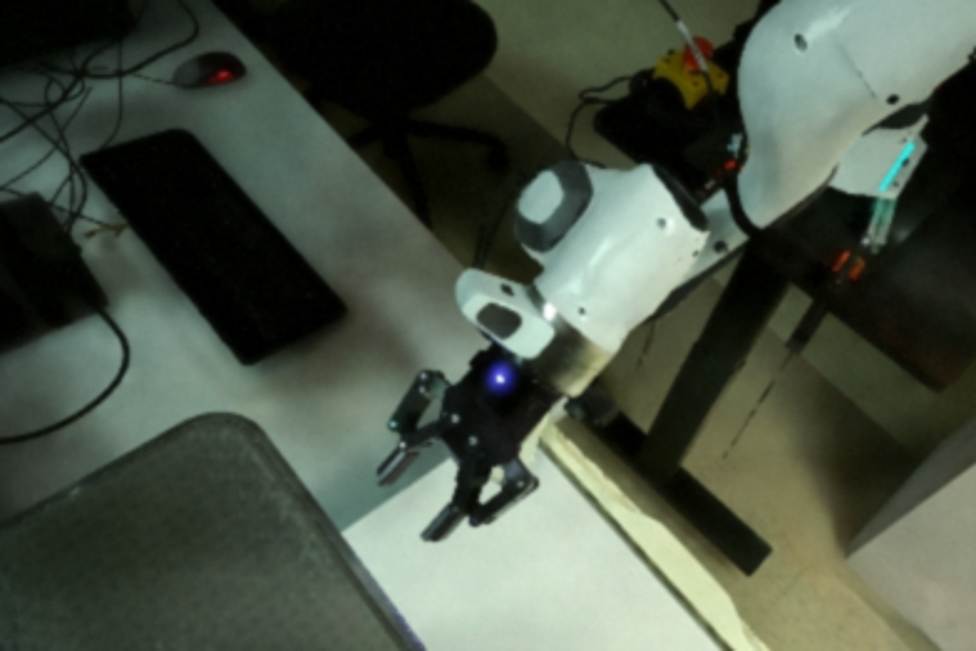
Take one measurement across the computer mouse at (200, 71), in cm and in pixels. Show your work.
Actual size ≈ 11.3 cm
Endpoints: (171, 79), (241, 62)
Size in pixels = sqrt((241 - 171)^2 + (79 - 62)^2) = 72 px
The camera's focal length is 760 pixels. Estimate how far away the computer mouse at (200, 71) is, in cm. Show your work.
Depth = focal length * actual size / size in pixels = 760 * 11.3 / 72 = 119.3 cm
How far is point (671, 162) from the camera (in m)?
1.072
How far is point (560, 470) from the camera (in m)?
0.828
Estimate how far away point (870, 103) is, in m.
0.509
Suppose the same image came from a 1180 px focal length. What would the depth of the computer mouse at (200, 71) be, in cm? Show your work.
Depth = focal length * actual size / size in pixels = 1180 * 11.3 / 72 = 185.2 cm
